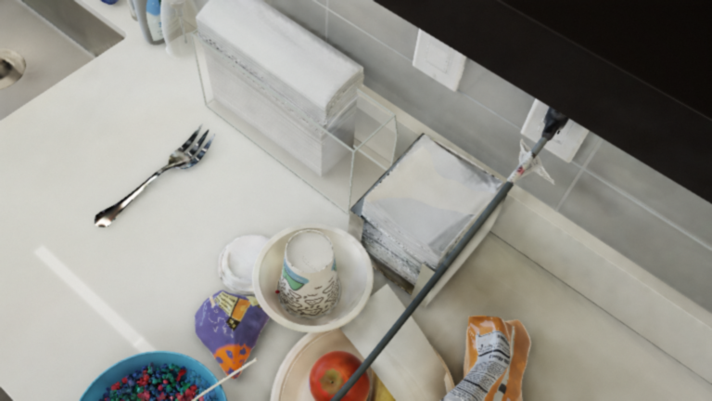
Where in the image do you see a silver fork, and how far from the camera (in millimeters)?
(111, 214), 928 millimeters

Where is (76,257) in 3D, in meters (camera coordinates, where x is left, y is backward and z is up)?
(0.386, -0.893, -0.079)

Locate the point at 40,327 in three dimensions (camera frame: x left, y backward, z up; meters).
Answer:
(0.409, -0.838, -0.164)

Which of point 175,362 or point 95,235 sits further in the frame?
point 95,235

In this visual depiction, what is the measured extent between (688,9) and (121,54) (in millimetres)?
999

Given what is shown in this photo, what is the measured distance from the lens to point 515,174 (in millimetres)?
681

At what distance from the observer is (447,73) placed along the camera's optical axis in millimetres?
812

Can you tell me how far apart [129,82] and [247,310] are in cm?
47.1

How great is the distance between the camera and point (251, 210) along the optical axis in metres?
0.951

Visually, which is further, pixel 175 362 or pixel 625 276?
pixel 625 276

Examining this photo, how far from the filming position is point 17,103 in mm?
1236

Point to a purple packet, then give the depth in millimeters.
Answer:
(230, 316), 823 millimeters

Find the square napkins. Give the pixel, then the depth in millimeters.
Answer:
(444, 183), 835 millimeters

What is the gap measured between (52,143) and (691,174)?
94.9 cm

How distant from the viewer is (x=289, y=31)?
0.869m

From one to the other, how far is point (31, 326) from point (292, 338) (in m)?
0.337

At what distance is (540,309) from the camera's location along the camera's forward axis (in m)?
0.895

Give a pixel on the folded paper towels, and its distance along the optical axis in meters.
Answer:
(325, 63), 0.844 meters

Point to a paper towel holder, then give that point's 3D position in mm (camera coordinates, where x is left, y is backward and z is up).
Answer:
(377,126), at (-32, -943, 107)

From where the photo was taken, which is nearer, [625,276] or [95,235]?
[625,276]

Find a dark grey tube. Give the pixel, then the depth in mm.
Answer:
[359, 374], 694 mm

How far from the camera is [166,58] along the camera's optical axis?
3.603ft

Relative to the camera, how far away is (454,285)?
35.69 inches
